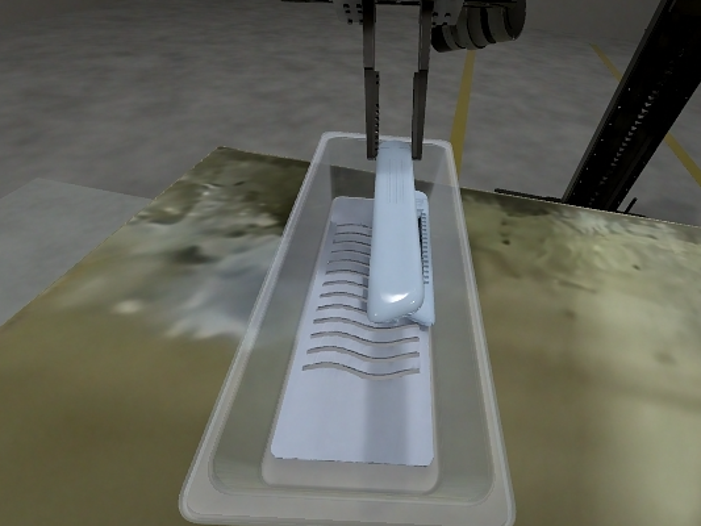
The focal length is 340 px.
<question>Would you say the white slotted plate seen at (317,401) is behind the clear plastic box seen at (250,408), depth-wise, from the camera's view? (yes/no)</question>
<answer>Yes</answer>
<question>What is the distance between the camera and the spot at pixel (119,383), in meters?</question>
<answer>0.232 m</answer>
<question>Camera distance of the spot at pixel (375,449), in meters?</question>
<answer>0.188 m</answer>
